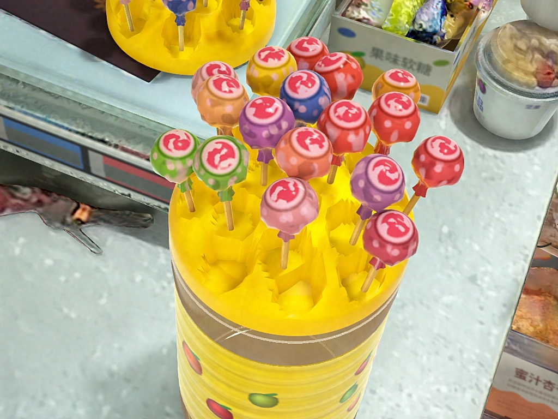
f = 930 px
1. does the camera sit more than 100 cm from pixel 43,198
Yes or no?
no
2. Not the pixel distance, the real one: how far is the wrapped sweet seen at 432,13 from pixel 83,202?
36.2 cm
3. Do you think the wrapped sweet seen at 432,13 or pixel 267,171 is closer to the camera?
pixel 267,171
